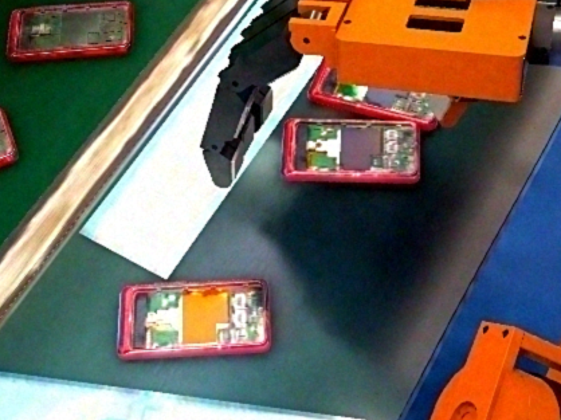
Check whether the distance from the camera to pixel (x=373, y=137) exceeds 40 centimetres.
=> yes
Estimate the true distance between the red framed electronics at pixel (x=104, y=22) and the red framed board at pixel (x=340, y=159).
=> about 29.1 centimetres
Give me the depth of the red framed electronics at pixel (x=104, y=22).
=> about 98.9 centimetres
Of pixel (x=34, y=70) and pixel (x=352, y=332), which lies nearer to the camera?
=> pixel (x=352, y=332)
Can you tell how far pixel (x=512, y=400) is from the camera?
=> about 48.1 centimetres
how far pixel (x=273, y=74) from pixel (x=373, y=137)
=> about 22.4 centimetres
